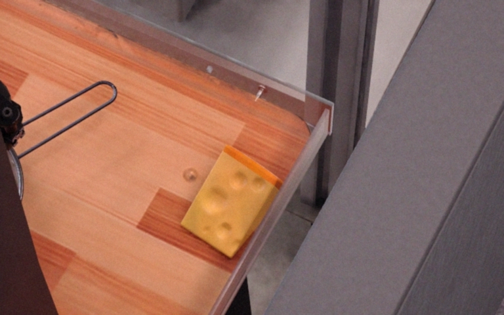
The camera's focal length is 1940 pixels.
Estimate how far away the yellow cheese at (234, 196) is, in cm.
116.4
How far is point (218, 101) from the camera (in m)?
1.20
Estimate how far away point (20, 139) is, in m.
1.19
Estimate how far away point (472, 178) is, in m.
1.00
